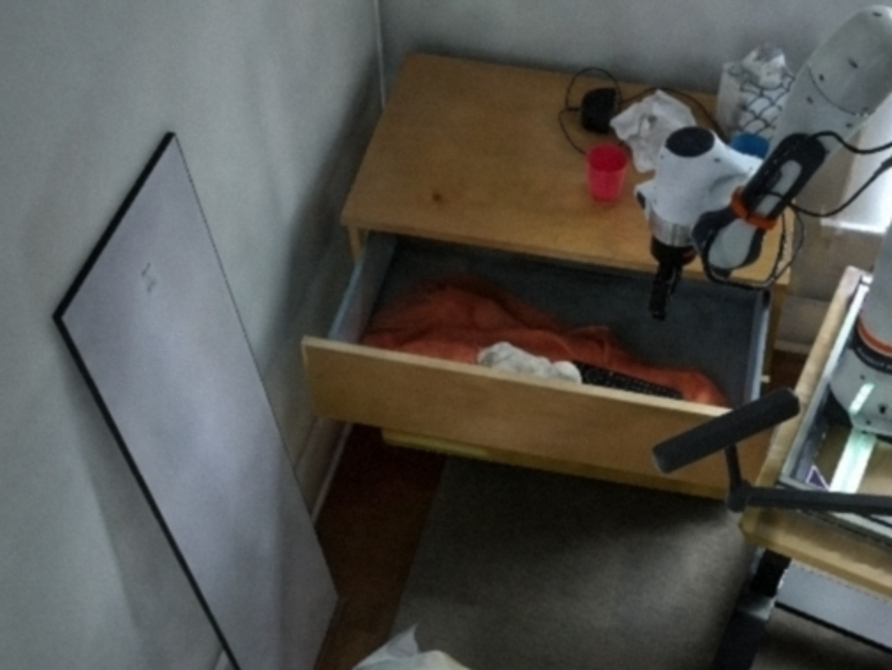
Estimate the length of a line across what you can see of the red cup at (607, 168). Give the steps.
Real span ≈ 10.3 cm
Endpoints: (607, 145), (607, 202)
Span in pixels = 202 - 145 = 57 px
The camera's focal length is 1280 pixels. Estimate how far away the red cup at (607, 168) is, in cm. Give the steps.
Depth = focal length · real span / span in pixels = 1280 · 10.3 / 57 = 231.3 cm
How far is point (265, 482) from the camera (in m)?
2.173
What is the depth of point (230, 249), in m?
2.029
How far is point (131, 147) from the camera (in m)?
1.620
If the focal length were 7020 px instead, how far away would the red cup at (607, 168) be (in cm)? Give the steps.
Depth = focal length · real span / span in pixels = 7020 · 10.3 / 57 = 1268.5 cm
